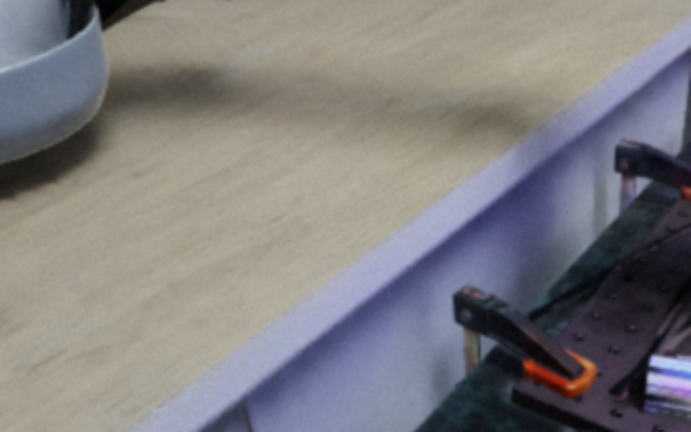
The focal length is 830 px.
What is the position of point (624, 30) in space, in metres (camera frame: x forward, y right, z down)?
(0.713, 0.241, -0.159)

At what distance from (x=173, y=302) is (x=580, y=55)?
405 millimetres

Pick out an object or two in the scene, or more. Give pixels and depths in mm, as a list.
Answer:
- bowl (1, 106): 518 mm

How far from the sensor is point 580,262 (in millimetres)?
620

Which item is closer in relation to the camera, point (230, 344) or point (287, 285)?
point (230, 344)

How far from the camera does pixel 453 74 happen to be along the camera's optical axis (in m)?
0.670

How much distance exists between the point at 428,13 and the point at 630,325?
15.67 inches

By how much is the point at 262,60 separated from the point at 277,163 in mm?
205

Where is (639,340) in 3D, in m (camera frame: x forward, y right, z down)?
(0.517, 0.189, 0.080)

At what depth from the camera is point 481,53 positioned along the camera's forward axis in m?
0.703

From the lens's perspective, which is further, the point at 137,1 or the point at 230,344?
the point at 137,1

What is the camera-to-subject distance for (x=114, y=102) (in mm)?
699

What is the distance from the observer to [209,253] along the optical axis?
48.0 centimetres

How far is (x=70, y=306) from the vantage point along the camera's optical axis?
1.481 ft

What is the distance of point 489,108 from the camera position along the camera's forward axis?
1.991 feet

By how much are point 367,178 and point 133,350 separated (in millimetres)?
194

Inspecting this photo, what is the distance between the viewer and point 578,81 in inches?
24.86
